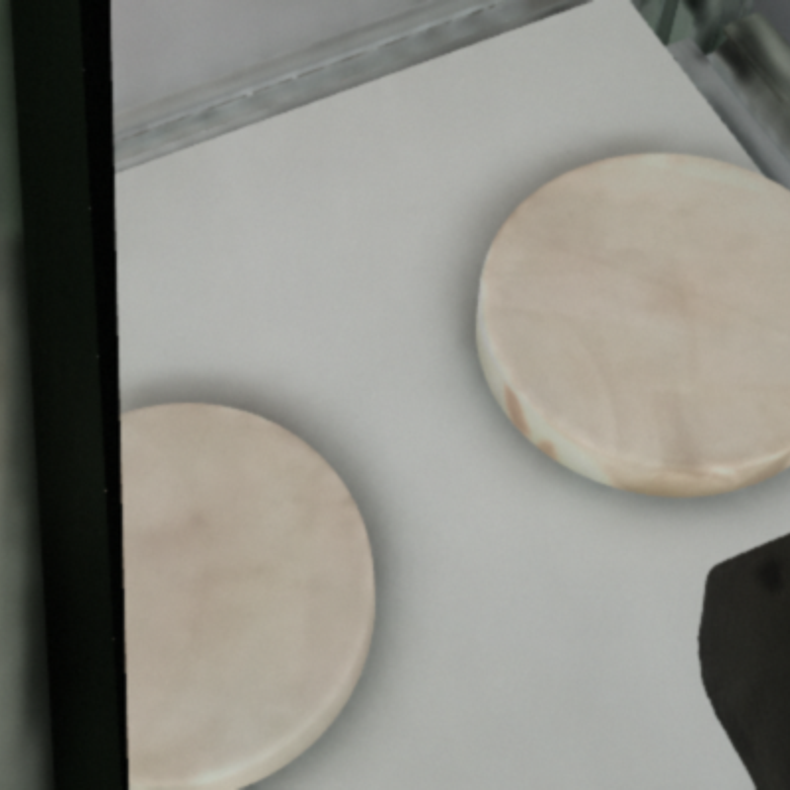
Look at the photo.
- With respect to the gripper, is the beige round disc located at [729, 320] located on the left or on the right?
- Aligning the TCP with the beige round disc located at [729, 320] requires a shift to the right.
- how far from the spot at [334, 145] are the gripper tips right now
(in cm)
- The spot at [334, 145] lies roughly 23 cm from the fingertips.
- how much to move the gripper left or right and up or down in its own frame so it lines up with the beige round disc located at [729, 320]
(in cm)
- The alignment correction needed for the beige round disc located at [729, 320] in the end effector's frame is 11 cm to the right and 4 cm down.
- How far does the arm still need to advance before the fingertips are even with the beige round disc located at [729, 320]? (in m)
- Along where the gripper points, the separation between its tips and the beige round disc located at [729, 320] is 0.15 m.
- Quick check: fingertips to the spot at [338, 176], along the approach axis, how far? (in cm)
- Measured along the approach axis, the fingertips are short of the spot at [338, 176] by 22 cm.
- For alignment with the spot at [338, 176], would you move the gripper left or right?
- With respect to the fingers, the spot at [338, 176] is located on the right.
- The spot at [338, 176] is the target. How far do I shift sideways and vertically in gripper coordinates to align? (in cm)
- The sideways and vertical offset from the gripper's axis to the spot at [338, 176] is 2 cm to the right and 2 cm down.
